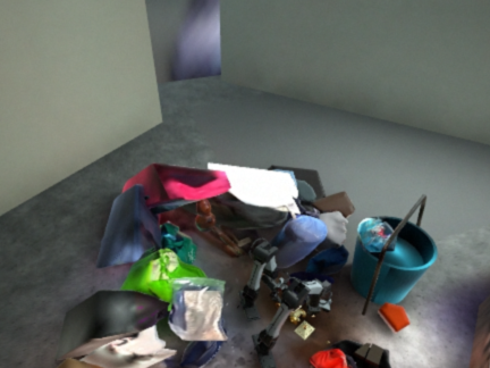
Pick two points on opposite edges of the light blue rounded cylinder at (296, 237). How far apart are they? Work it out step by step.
True size ≈ 25.9 cm
Opposite edges: (288, 220), (306, 255)
Size in the image = √((306 − 288)² + (255 − 220)²) = 39 px
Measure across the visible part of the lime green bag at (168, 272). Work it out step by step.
True size ≈ 27.9 cm
Opposite edges: (156, 297), (177, 255)
Size in the image = √((177 − 156)² + (297 − 255)²) = 47 px
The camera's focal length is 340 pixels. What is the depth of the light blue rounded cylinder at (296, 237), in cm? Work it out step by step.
Distance from the camera = focal length × true size / size in the image = 340 × 25.9 / 39 = 225.8 cm
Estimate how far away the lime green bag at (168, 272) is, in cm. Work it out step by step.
Distance from the camera = focal length × true size / size in the image = 340 × 27.9 / 47 = 201.8 cm
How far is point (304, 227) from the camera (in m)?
2.146
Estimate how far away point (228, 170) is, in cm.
243.1
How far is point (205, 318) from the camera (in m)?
1.757
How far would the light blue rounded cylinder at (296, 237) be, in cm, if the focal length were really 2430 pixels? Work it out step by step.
Distance from the camera = focal length × true size / size in the image = 2430 × 25.9 / 39 = 1613.8 cm
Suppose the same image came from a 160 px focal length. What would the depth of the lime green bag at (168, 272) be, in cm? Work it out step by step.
Distance from the camera = focal length × true size / size in the image = 160 × 27.9 / 47 = 95.0 cm
